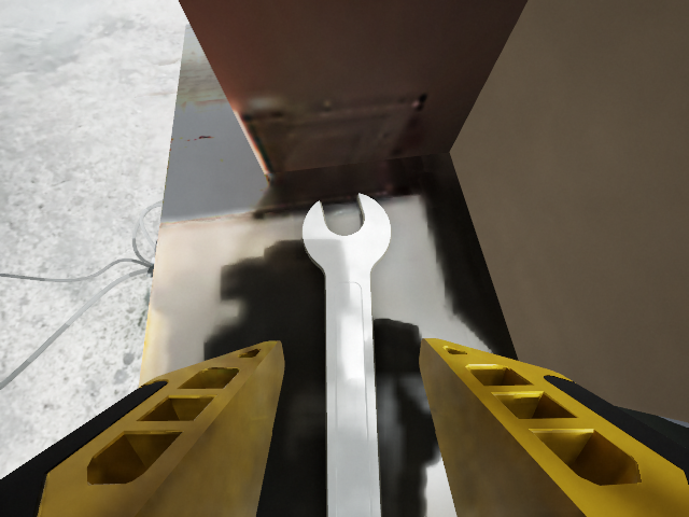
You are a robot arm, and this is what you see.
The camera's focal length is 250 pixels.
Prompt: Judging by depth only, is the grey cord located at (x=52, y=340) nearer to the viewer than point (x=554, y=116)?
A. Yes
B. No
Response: B. No

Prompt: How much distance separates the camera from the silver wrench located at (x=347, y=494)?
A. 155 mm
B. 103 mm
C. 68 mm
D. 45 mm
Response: B. 103 mm

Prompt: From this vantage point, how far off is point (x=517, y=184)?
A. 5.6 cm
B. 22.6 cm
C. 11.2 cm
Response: C. 11.2 cm

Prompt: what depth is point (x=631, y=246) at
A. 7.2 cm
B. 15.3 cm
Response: A. 7.2 cm

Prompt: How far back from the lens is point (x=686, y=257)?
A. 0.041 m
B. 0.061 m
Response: B. 0.061 m

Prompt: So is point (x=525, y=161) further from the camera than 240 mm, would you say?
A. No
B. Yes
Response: A. No

